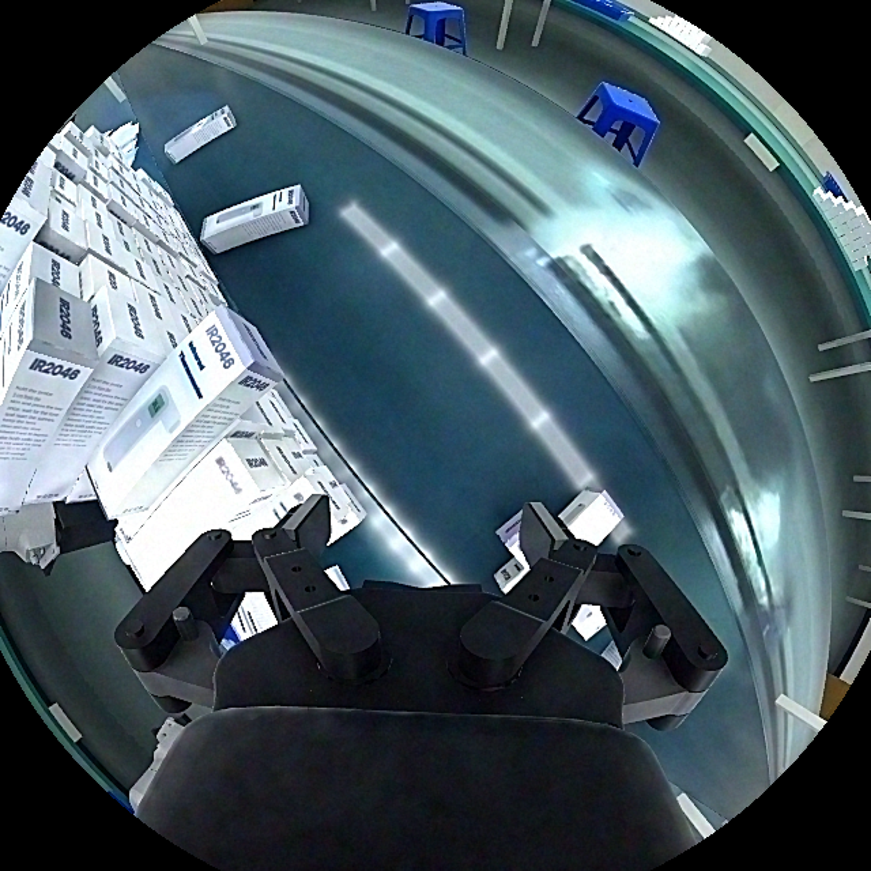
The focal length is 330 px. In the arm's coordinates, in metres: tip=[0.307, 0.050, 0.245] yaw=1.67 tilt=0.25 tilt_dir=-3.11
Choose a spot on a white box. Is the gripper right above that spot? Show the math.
White box: pixel (204, 374)
Going straight down, the gripper lands at: (424, 473)
Offset right in the image ≈ -0.130 m
Offset up in the image ≈ 0.066 m
Image right, in the arm's axes = (cos(yaw), sin(yaw)) = (cos(1.67), sin(1.67)) = (-0.099, 0.995)
Image up, in the arm's axes = (-sin(yaw), cos(yaw)) = (-0.995, -0.099)
Move = offset right × image right + offset up × image up = -0.130 × (-0.099, 0.995) + 0.066 × (-0.995, -0.099) = (-0.053, -0.136) m
Goal = tip + move = (0.307, 0.050) + (-0.053, -0.136) = (0.254, -0.086) m
Distance to move = √((-0.053)² + (-0.136)²) = 0.146 m
Lined up (within 0.02 m)? 0.146 ≥ 0.02, so no
